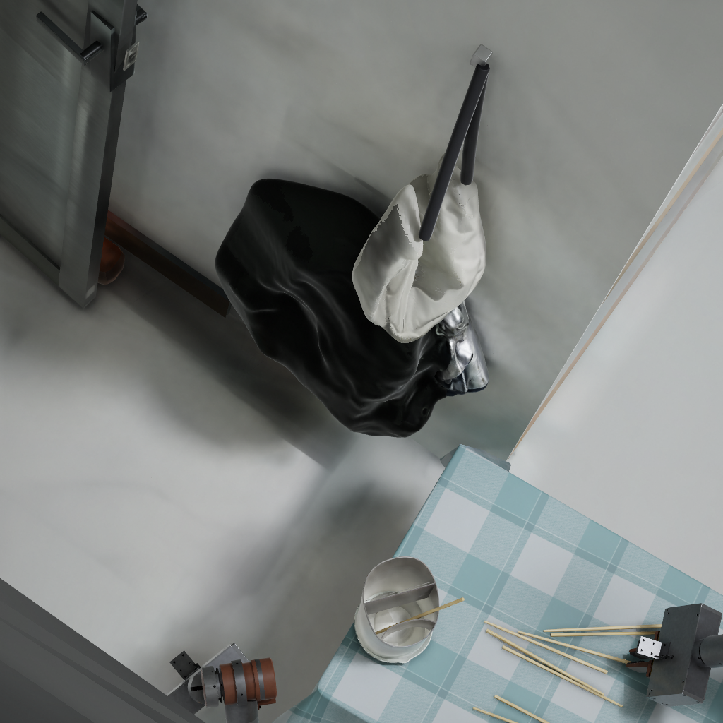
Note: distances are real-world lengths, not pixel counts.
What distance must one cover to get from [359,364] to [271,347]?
26.9cm

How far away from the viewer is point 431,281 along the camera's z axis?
13.490ft

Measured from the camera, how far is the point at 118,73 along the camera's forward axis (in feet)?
13.37

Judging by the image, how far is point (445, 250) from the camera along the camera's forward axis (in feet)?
13.32

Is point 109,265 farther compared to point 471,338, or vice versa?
point 109,265

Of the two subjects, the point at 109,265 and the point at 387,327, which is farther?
the point at 109,265

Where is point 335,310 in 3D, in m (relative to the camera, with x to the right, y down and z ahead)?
(-0.040, -0.078, 4.337)

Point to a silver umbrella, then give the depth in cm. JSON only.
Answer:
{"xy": [472, 379], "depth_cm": 443.3}

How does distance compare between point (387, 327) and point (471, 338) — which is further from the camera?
point (471, 338)

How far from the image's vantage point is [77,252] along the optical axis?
15.592 feet

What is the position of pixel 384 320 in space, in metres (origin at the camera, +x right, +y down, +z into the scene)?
(0.033, -0.059, 4.095)

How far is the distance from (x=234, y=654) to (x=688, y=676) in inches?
27.55

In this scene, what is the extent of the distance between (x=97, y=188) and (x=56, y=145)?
3.66 inches

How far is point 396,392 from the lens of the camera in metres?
4.39

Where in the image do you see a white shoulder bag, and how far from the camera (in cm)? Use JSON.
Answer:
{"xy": [420, 284], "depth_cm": 412.2}

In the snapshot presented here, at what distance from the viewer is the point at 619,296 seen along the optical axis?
16.210 ft

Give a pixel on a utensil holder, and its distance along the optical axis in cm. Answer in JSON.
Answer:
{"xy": [420, 599], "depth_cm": 432.1}

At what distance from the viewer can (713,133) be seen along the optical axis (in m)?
4.72

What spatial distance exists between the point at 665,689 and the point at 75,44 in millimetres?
1293

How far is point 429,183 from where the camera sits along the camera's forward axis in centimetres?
405.1
